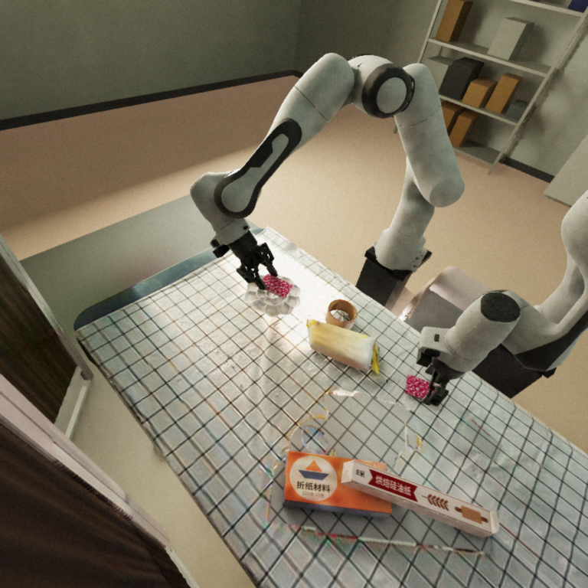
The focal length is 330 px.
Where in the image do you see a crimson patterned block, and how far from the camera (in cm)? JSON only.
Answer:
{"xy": [274, 285], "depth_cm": 99.6}

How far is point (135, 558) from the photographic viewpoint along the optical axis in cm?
51.6

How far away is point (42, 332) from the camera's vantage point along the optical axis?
3.836ft

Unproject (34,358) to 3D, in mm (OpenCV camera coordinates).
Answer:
(-879, 219, 1125)

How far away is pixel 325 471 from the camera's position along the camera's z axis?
2.216ft

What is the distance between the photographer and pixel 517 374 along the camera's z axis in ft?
3.35

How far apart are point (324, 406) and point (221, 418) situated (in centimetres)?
24.8

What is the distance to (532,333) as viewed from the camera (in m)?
0.64

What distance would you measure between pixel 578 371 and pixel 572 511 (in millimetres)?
1619

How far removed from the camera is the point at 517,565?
65.4 centimetres

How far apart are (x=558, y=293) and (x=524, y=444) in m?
0.40

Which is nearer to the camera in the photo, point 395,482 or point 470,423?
point 395,482

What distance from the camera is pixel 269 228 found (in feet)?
4.16

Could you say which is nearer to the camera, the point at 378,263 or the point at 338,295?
the point at 338,295

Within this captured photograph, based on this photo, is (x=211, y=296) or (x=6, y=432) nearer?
(x=6, y=432)

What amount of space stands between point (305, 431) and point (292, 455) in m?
0.09

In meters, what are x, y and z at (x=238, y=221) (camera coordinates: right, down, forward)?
(-0.148, -0.193, 0.888)

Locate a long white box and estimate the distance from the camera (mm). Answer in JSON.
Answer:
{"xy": [432, 498], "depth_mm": 651}

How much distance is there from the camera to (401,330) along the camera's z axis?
1.02 meters
